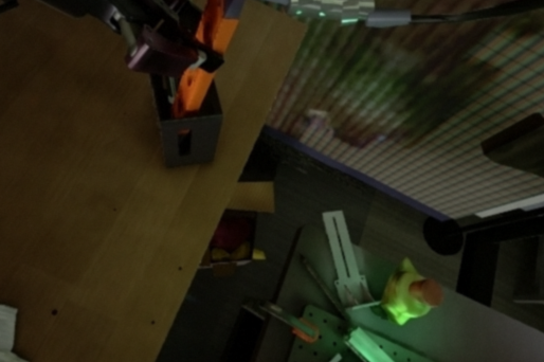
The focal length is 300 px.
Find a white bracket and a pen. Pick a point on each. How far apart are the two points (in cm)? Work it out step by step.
White bracket: at (351, 287), depth: about 51.7 cm
Pen: at (315, 276), depth: about 50.6 cm
Offset in the image plane: about 6.8 cm
Depth offset = 51.7 - 50.6 = 1.1 cm
Straight-line distance = sqrt(offset in the image plane^2 + depth offset^2) = sqrt(6.8^2 + 1.1^2) = 6.9 cm
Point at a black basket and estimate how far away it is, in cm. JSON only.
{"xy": [201, 145], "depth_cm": 43.8}
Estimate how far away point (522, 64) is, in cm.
73.8
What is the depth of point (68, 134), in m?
0.48
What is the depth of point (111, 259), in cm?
43.5
